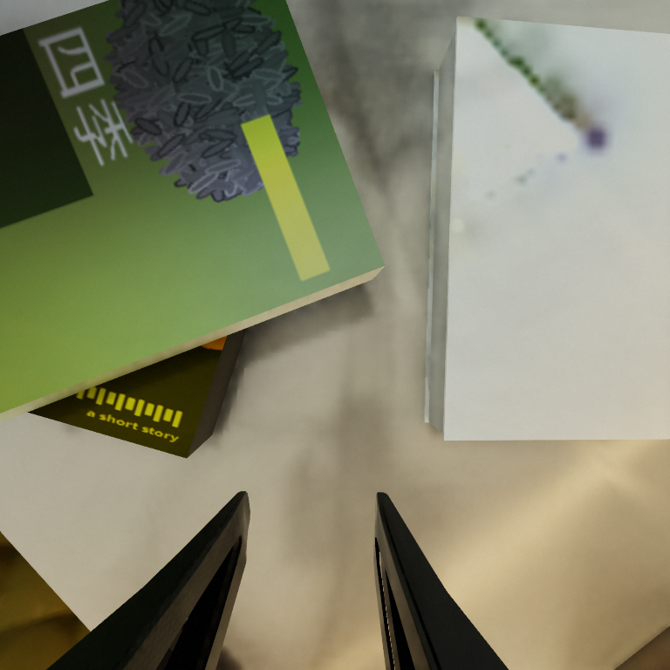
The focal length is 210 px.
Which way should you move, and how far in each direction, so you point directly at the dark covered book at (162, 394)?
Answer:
left 4.1 inches, then up 0.5 inches
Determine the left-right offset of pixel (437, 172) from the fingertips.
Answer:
right 3.6 inches
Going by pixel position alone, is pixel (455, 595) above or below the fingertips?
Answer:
below
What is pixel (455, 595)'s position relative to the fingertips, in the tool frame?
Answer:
right 4.6 inches, then down 7.3 inches, then forward 2.3 inches
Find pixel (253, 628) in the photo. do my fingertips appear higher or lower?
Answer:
higher
